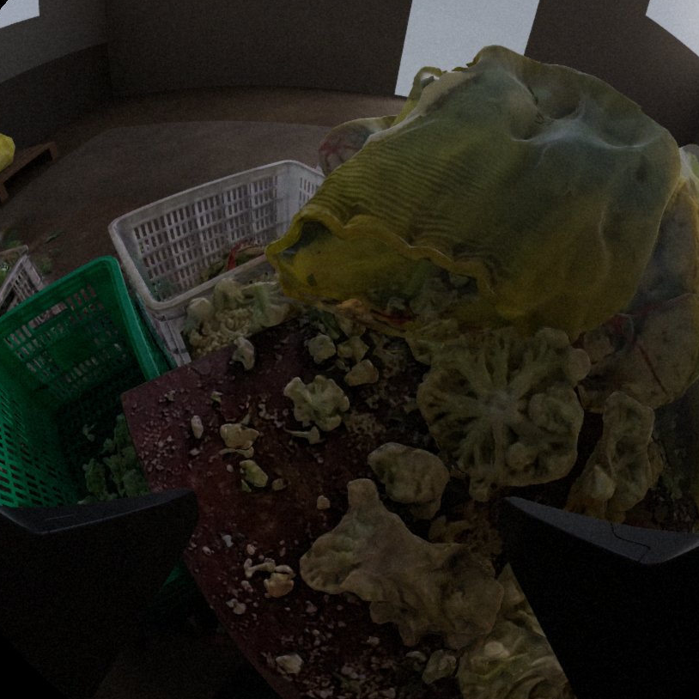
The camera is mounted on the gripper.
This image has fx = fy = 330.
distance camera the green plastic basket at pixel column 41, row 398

52.5 centimetres

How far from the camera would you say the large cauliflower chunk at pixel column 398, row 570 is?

20.4 centimetres

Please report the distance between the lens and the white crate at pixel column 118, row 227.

56.6 centimetres

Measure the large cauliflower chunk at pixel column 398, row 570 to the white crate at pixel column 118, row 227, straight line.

76.0 centimetres

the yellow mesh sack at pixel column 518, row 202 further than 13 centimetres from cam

yes

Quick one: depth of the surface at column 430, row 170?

26.2 centimetres

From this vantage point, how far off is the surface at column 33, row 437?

43.4 centimetres

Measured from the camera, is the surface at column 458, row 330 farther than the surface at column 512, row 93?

yes

